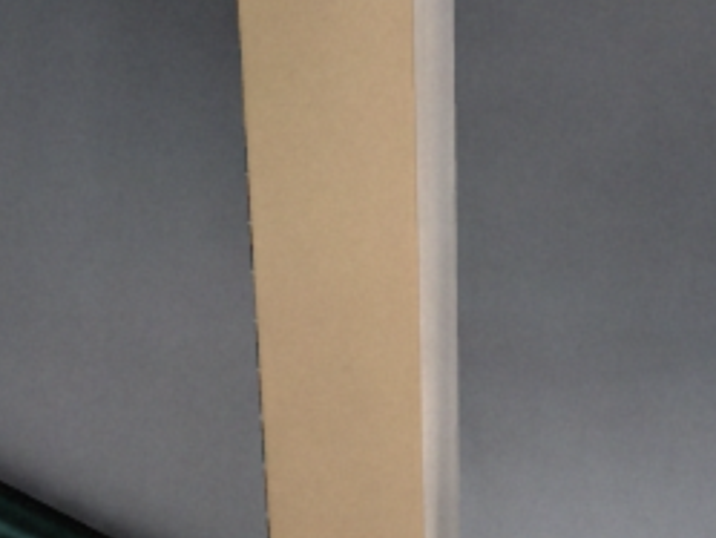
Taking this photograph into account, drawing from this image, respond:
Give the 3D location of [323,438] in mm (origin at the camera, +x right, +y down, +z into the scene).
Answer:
(-1, 6, 70)

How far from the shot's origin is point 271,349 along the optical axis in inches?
2.70

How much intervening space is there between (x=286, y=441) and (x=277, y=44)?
0.050ft

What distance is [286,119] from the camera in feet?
0.213

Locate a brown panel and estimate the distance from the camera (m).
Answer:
(343, 197), 0.066 m

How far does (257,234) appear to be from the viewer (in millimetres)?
67

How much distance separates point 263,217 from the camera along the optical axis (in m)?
0.067

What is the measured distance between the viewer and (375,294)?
68 mm

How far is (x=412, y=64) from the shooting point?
0.064 meters

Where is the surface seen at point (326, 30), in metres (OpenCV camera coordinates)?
(-0.001, -0.008, 0.064)

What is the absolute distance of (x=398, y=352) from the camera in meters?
0.069

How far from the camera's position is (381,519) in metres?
0.072
